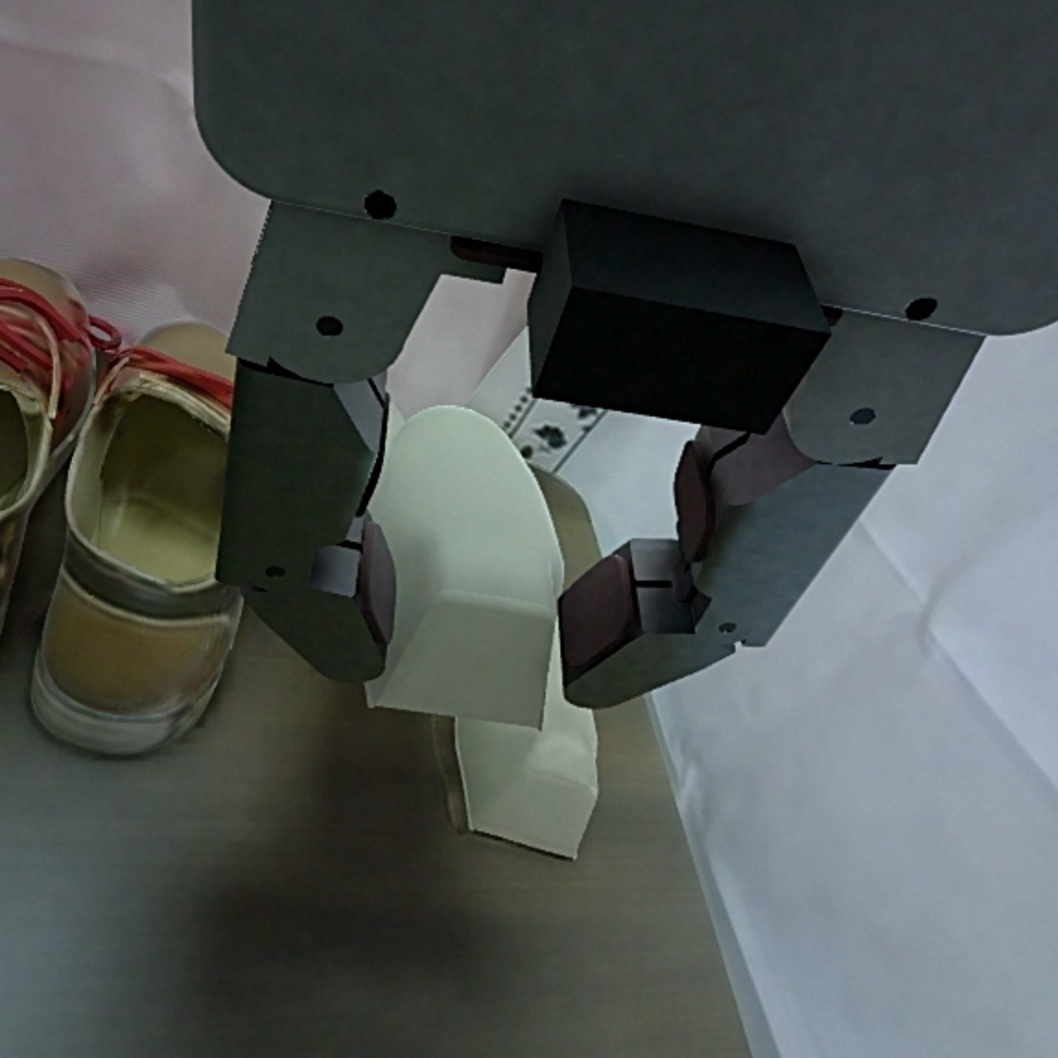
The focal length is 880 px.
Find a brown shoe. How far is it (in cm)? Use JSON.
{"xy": [152, 470], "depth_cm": 45.8}
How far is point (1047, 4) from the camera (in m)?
0.117
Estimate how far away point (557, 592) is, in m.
0.300
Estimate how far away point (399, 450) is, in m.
0.331
